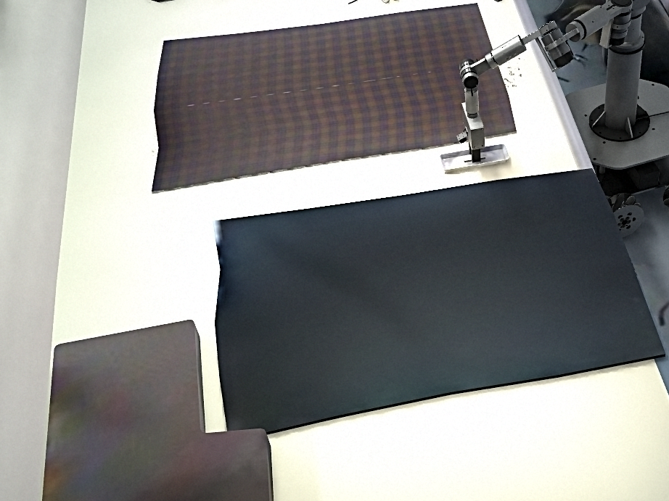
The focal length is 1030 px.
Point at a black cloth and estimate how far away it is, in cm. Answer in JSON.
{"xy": [558, 276], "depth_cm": 308.3}
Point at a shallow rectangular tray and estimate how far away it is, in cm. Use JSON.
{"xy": [498, 153], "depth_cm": 346.8}
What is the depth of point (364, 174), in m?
3.439
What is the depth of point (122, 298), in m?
3.136
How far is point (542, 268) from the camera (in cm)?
310.7
